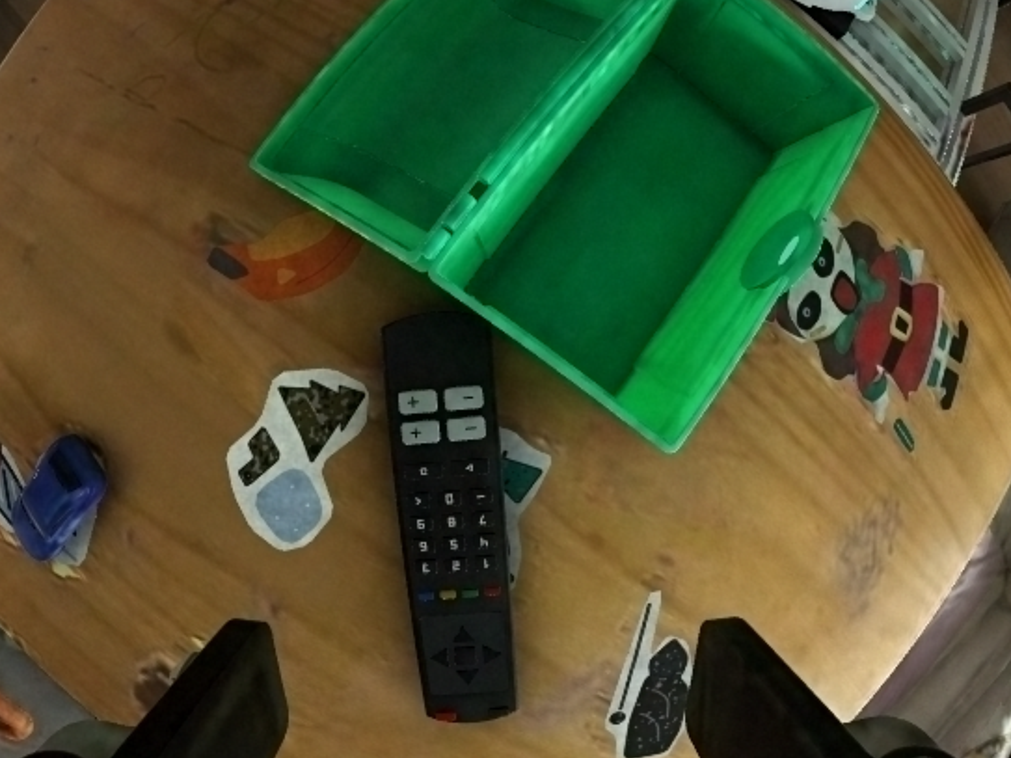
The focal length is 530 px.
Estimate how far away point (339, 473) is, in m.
0.190
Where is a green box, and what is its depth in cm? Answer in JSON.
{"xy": [537, 148], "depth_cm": 12.2}
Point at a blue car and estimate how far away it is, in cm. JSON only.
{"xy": [60, 488], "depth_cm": 16.5}
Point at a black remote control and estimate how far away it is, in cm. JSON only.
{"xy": [451, 485], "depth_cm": 17.6}
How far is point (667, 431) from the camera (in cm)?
13.5
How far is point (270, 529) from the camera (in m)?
0.192
